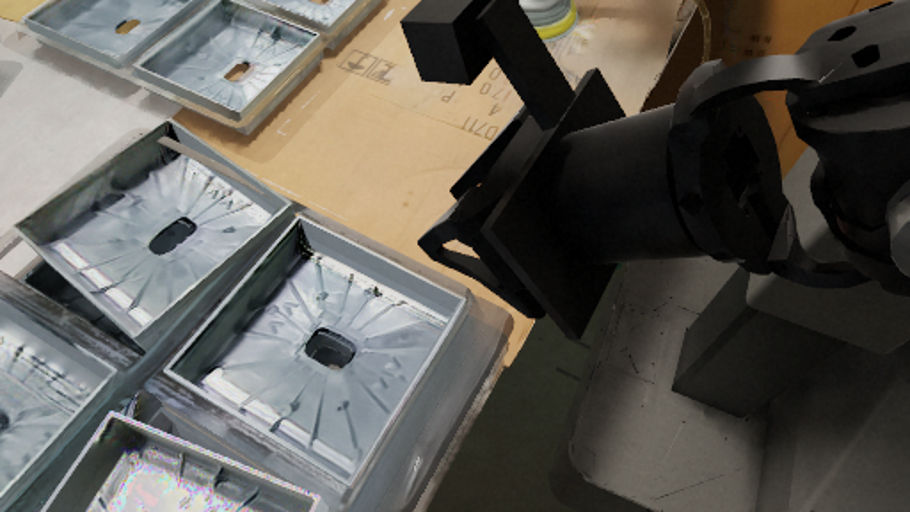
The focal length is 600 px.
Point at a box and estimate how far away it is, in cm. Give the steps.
Location: (253, 365)
Opposite edges: (256, 431), (369, 249)
Size in the image = sqrt((369 - 256)^2 + (431 - 249)^2) = 214 px
Physical size ≈ 13.4 cm
Depth = focal length * physical size / size in the image = 600 * 13.4 / 214 = 37.6 cm
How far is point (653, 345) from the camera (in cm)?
99.4
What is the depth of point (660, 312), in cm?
103.1
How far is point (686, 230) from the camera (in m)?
0.202
